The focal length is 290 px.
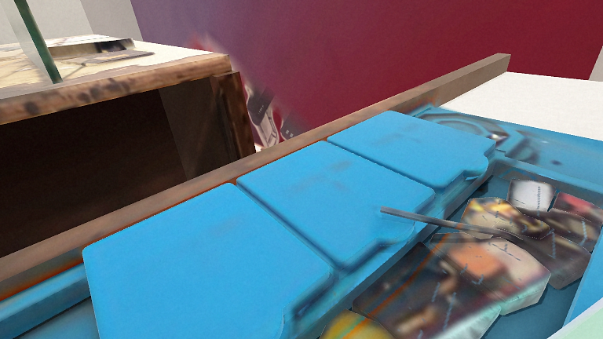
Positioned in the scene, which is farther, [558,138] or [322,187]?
[558,138]

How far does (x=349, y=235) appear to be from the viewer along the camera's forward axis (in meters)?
0.073

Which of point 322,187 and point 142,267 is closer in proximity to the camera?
point 142,267

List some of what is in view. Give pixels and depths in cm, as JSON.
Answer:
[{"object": "blue compartment lid", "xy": [313, 178], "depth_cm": 9.7}, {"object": "small white block", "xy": [529, 191], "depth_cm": 9.5}]

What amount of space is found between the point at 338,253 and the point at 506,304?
0.119 feet

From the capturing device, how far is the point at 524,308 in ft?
0.215

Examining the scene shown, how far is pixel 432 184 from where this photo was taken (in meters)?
0.090

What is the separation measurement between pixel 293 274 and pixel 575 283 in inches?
2.65

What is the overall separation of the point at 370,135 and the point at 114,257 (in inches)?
3.85

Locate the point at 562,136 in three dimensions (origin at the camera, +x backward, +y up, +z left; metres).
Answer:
(-0.134, 0.015, -0.119)

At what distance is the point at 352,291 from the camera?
66 mm

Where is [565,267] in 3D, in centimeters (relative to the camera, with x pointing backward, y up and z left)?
(-6.9, -2.3, -6.2)

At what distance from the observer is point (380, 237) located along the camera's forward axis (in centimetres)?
7.2

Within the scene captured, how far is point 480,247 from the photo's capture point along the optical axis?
0.075 metres

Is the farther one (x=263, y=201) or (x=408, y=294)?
(x=263, y=201)

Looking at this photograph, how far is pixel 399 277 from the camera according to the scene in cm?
7.1

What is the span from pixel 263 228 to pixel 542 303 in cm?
6.7

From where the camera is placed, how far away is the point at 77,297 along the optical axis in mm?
74
